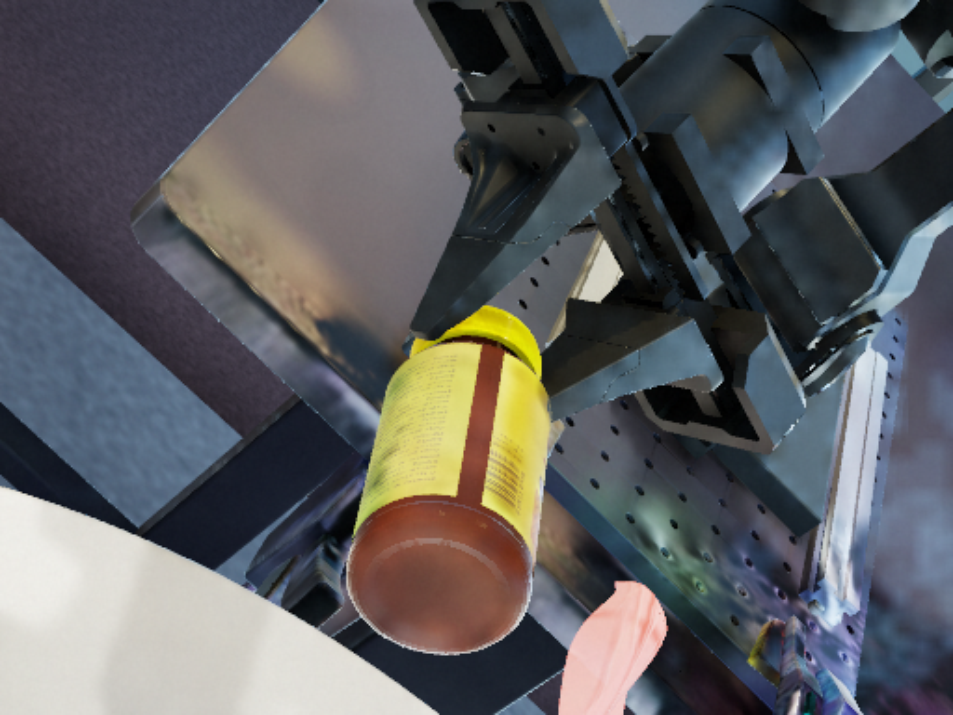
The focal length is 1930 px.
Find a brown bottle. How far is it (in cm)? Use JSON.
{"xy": [486, 477], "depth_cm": 51.4}
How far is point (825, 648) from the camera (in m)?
1.016
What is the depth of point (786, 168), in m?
0.636
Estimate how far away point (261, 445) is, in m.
1.948
